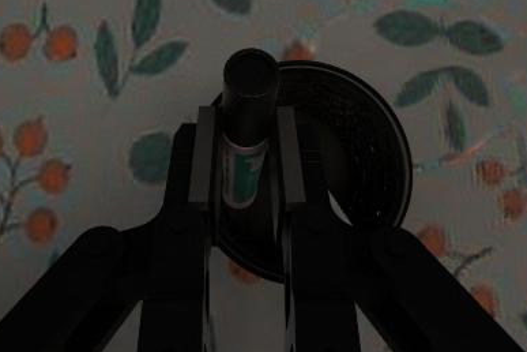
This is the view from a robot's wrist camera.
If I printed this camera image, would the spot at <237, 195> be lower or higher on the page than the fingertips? Lower.
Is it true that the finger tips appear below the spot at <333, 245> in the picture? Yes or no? No.
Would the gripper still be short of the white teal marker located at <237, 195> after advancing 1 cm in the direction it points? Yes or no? Yes.
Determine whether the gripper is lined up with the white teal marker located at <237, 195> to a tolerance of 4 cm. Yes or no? No.
